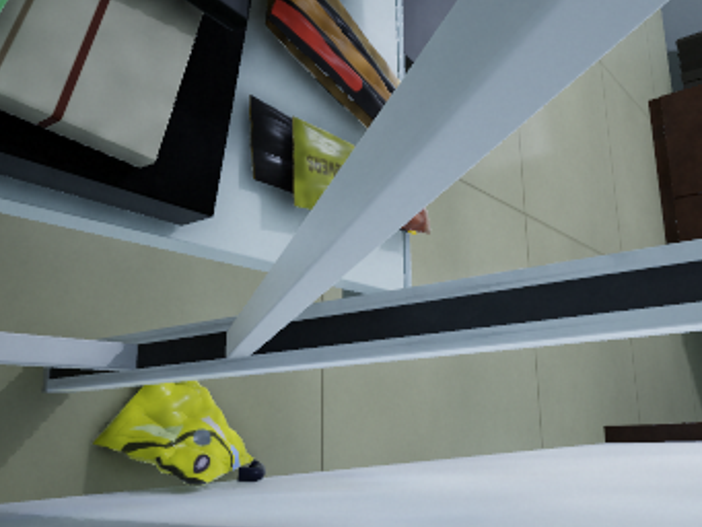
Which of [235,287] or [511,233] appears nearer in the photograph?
[235,287]

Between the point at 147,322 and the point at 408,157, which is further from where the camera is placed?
the point at 147,322

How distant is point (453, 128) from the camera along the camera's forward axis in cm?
14.7

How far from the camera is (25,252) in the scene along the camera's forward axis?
776 mm

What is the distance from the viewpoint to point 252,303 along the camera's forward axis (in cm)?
44.4

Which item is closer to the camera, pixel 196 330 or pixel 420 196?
pixel 420 196

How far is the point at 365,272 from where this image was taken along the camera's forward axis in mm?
494

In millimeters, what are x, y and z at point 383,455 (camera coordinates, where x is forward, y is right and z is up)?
(1193, 57, -326)

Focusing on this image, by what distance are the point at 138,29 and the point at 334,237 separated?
158mm

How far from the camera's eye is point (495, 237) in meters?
1.652

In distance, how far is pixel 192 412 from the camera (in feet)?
2.807

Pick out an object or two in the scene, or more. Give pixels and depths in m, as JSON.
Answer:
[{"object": "yellow sack", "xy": [200, 439], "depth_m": 0.829}, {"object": "snack pack", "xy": [336, 54], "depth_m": 0.463}]

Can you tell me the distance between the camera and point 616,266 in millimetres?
397

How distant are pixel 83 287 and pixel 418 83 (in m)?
0.734

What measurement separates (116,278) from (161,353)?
233 millimetres

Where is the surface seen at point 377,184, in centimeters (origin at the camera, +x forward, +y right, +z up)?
(18.9, 0.7, 2.1)

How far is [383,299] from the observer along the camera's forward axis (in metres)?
0.502

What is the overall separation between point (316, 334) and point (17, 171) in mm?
277
